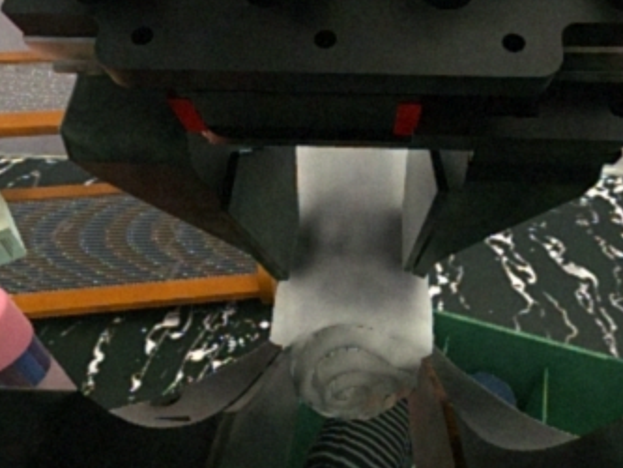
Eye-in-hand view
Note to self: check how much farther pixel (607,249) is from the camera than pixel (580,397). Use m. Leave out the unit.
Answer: 0.162
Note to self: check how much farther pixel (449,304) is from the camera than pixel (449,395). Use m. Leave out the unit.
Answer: 0.286
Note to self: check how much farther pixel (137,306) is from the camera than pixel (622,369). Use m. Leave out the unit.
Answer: 0.149
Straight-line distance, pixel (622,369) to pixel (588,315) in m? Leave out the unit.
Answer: 0.143
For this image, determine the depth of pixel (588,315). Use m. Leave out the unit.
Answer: 0.349
